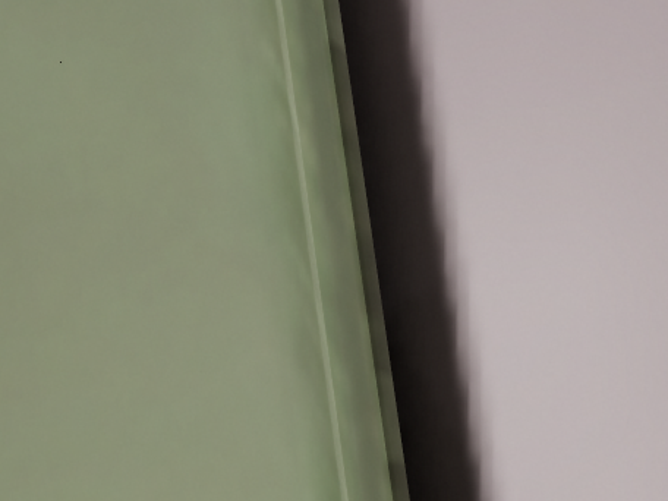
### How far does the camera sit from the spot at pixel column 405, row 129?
Its depth is about 0.205 m.

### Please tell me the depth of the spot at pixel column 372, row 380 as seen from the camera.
The camera is 0.183 m from the spot at pixel column 372, row 380.

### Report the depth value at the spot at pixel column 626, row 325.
About 0.189 m from the camera.

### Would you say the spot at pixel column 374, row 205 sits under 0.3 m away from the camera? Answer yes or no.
yes

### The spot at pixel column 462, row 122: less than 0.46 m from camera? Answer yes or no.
yes

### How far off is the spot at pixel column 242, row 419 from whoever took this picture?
Depth: 0.204 m.

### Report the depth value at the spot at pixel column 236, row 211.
It's roughly 0.210 m from the lens.

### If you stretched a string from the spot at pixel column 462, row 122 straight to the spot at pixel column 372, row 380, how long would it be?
The distance is about 0.038 m.

